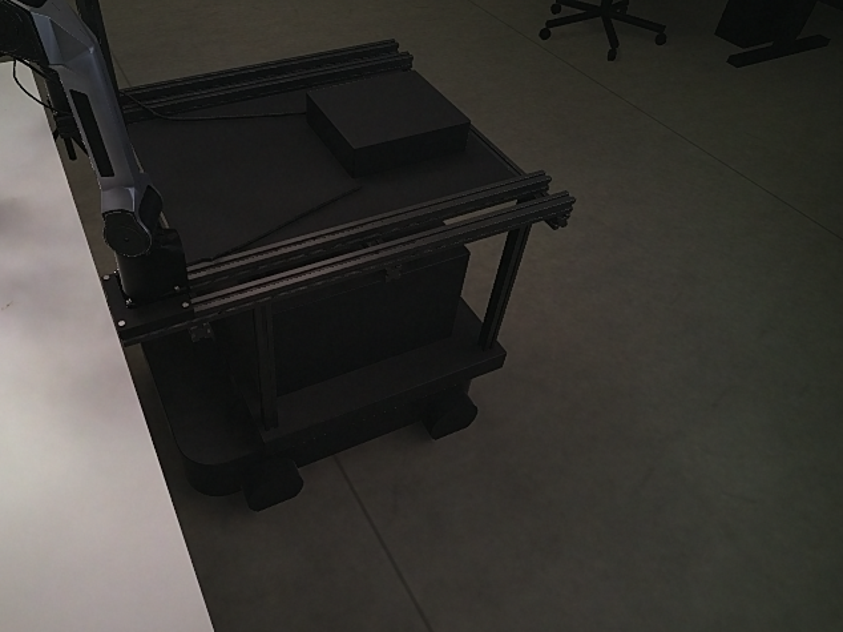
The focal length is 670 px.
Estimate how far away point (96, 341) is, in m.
0.95
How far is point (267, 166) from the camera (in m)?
1.31
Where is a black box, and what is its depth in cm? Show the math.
Position in the image: (406, 132)
Edges: (319, 137), (457, 108)
Size in pixels = √((457 − 319)² + (137 − 108)²) = 141 px
Physical size ≈ 28.4 cm
Distance = focal length × physical size / size in pixels = 670 × 28.4 / 141 = 135.0 cm
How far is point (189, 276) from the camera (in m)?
1.06
